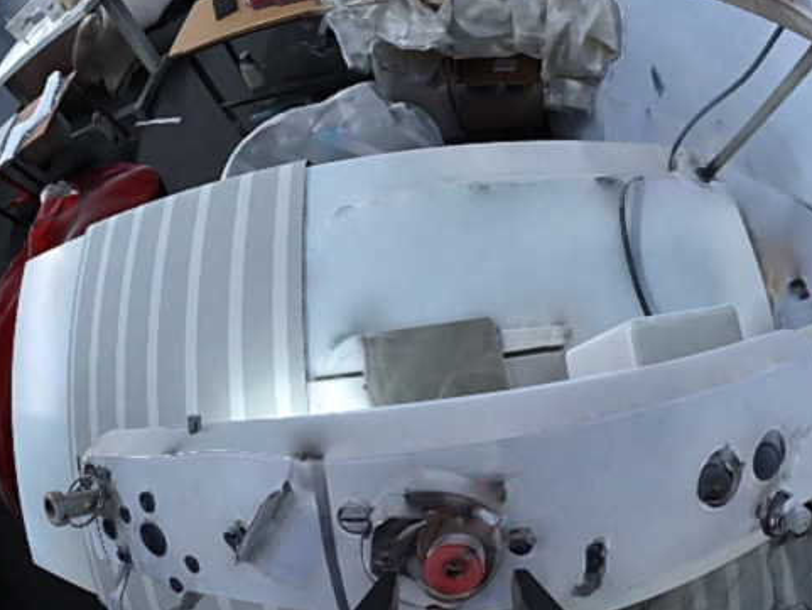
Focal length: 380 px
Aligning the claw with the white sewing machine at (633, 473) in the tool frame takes 0.07 meters to the right and 0.02 meters up.
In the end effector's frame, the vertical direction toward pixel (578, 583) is down.
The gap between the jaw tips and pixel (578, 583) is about 0.06 meters.
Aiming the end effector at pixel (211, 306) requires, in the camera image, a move up.
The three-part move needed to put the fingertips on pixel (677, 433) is 0.10 meters to the right, 0.03 meters up and 0.04 meters forward.
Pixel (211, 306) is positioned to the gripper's left.
